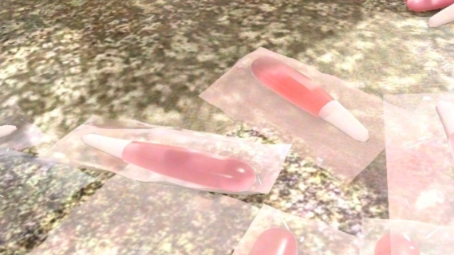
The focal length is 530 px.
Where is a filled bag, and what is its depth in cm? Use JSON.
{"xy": [218, 170], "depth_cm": 24.1}
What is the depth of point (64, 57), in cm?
40.3
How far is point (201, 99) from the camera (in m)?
0.336
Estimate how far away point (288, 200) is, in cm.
25.2
